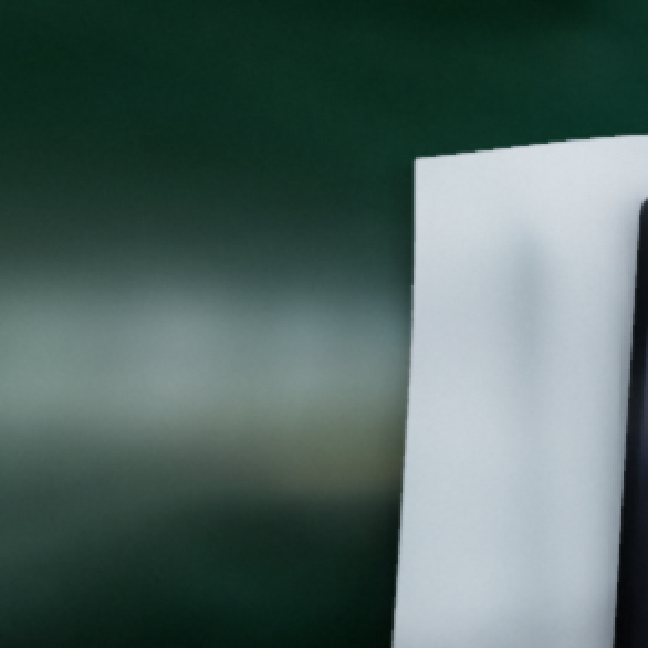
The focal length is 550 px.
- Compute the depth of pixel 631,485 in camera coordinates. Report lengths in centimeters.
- Close to 10.9 centimeters.
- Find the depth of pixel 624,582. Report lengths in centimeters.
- That's 10.6 centimeters.
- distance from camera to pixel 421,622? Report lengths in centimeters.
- 10.1 centimeters, roughly.
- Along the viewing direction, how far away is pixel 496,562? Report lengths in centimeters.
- Looks like 10.6 centimeters.
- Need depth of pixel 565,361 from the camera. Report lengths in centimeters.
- I'd say 11.6 centimeters.
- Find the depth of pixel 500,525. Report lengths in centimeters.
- I'd say 10.8 centimeters.
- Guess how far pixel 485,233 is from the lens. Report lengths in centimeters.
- That's 11.6 centimeters.
